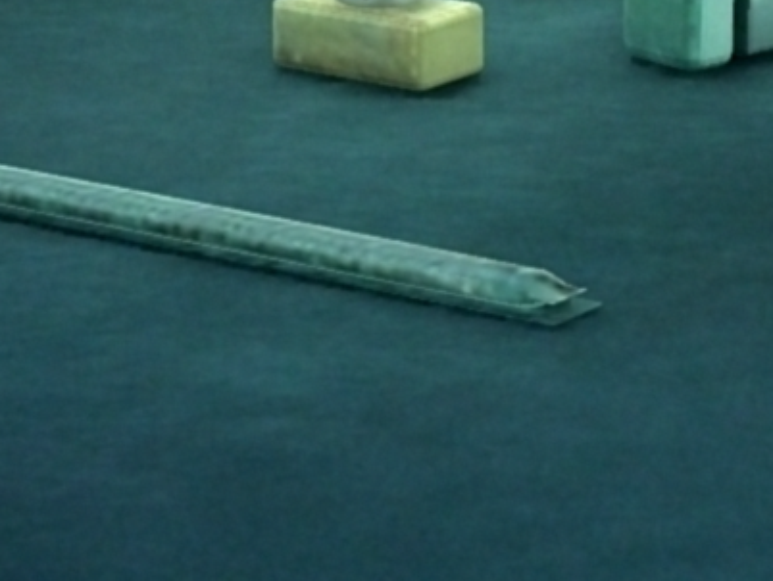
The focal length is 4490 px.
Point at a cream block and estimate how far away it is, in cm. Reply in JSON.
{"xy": [339, 41], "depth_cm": 98.8}
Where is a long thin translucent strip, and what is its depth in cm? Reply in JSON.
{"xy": [347, 258], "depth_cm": 83.4}
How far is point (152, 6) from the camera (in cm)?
106.2
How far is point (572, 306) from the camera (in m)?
0.818
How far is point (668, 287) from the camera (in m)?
0.834
